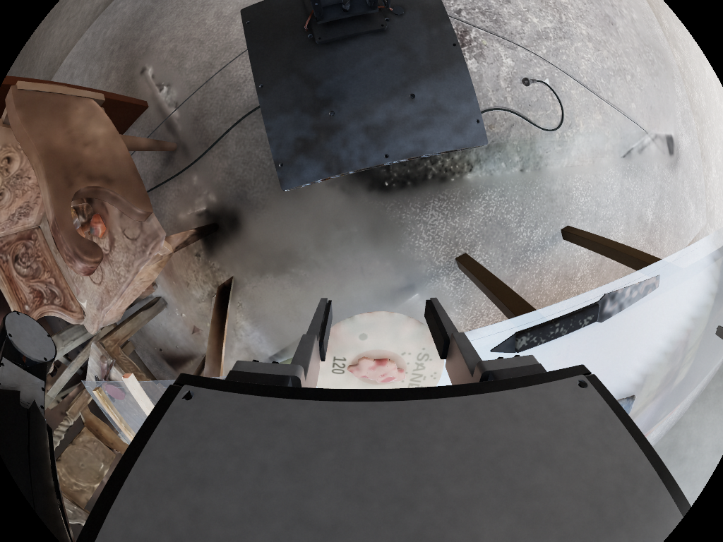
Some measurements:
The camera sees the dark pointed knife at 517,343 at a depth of 18 centimetres.
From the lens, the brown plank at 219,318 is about 93 centimetres away.
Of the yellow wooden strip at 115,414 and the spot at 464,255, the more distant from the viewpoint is the spot at 464,255.
